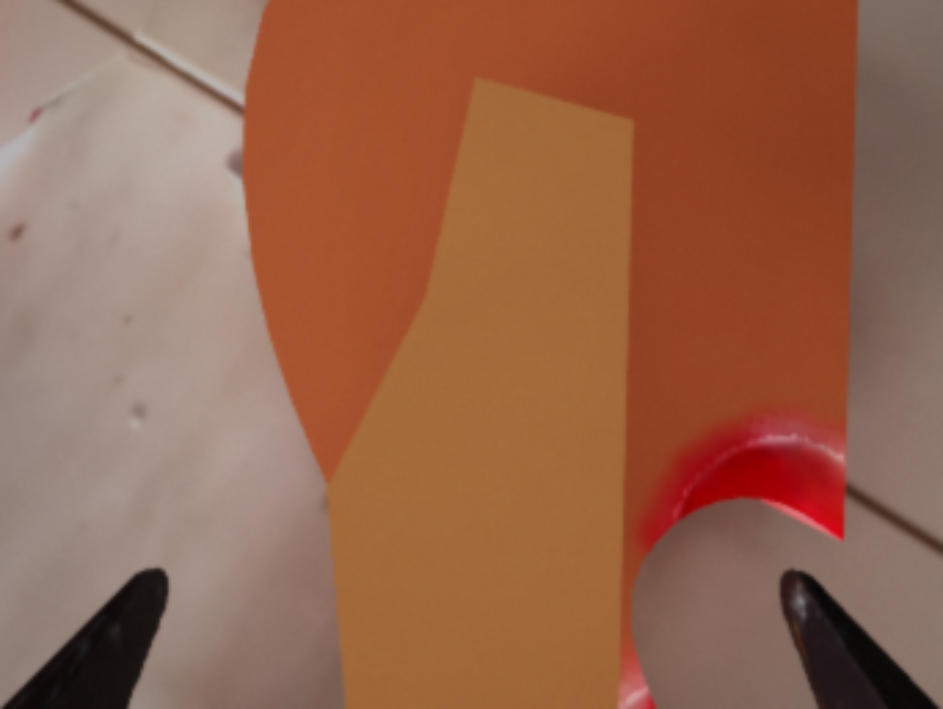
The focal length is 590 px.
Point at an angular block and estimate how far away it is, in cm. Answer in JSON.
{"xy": [519, 611], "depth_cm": 12.1}
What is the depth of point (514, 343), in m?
0.124
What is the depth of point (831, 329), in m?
0.171
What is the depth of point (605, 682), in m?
0.120
